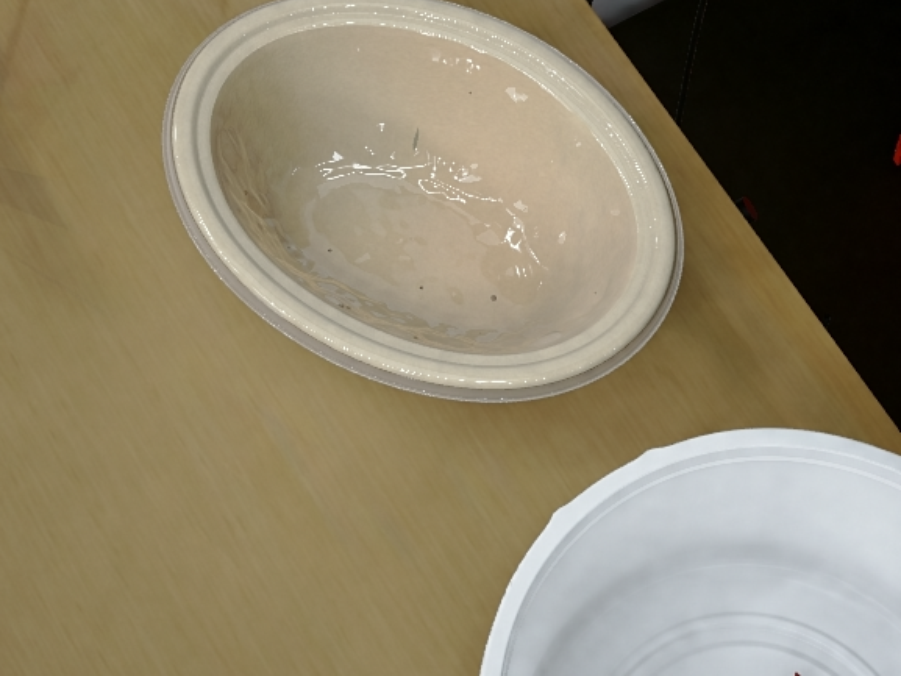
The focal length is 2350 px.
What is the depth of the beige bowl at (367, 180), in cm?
96.7
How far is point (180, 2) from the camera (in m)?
1.066
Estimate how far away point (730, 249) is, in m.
1.030
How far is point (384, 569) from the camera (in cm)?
96.2
